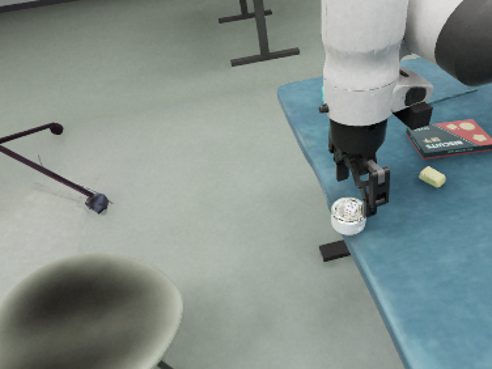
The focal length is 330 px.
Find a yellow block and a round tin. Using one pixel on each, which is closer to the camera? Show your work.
Yellow block: at (436, 181), depth: about 61.7 cm
Round tin: at (361, 224), depth: about 55.5 cm
Comparison: 55.5 < 61.7
Closer to the camera: round tin
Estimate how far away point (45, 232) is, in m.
1.650
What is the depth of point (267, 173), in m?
1.816
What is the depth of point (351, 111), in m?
0.389
